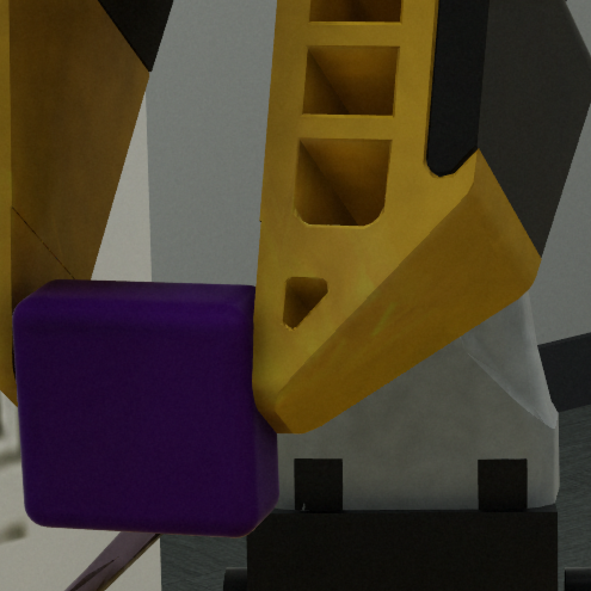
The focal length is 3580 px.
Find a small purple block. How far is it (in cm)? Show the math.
Location: (100, 453)
Edges: (145, 281), (145, 532)
Size in the image = 532 - 281 = 251 px
Actual size: about 3.0 cm
Distance from the camera = focal length * actual size / size in the image = 3580 * 3.0 / 251 = 42.8 cm
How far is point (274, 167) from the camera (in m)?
0.42
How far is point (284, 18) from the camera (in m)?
0.42
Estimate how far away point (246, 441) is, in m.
0.42
